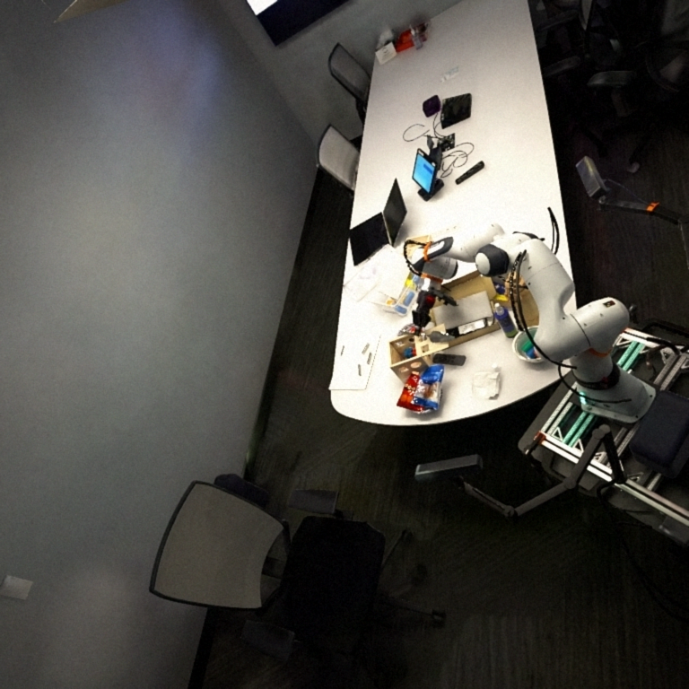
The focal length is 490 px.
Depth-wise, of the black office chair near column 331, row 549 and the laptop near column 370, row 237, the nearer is the black office chair.
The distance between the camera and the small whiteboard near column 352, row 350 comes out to 2.37 meters.
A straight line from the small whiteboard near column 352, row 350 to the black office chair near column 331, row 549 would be 0.89 meters long.
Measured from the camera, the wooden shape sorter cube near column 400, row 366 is 1.99 meters away.
